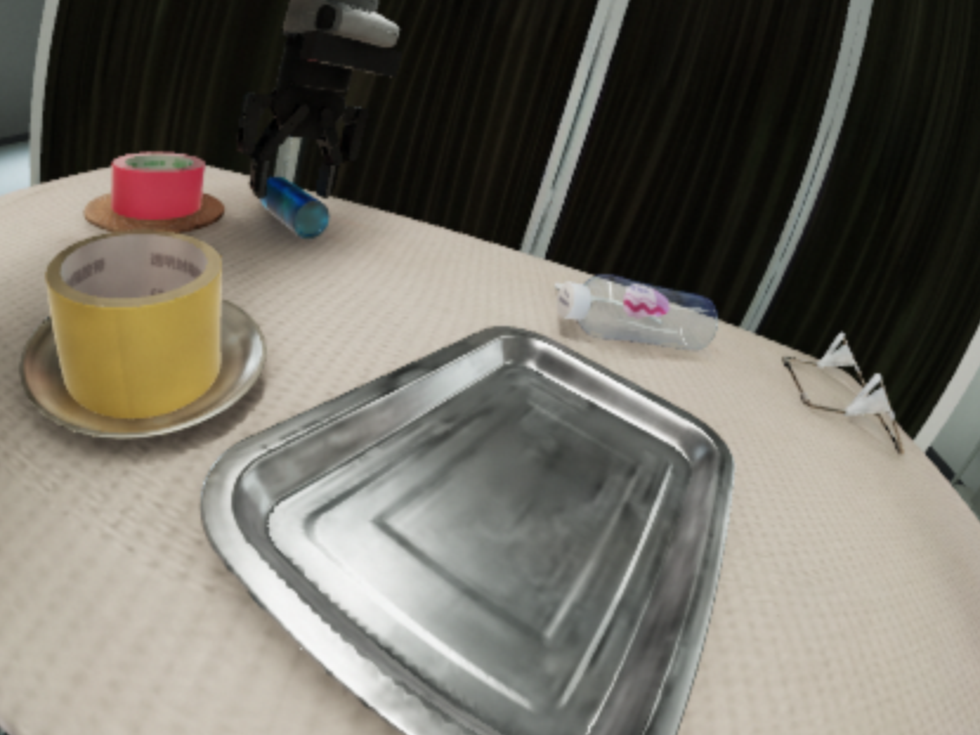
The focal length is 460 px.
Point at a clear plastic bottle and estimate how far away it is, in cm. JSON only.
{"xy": [690, 329], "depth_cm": 40.1}
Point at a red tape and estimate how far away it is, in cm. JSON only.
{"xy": [157, 199], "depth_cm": 33.8}
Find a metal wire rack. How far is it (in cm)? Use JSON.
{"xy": [844, 353], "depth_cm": 51.8}
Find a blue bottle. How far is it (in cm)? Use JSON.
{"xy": [289, 209], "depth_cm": 40.3}
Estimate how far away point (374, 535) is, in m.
0.16
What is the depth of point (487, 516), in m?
0.18
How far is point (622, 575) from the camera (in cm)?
16.8
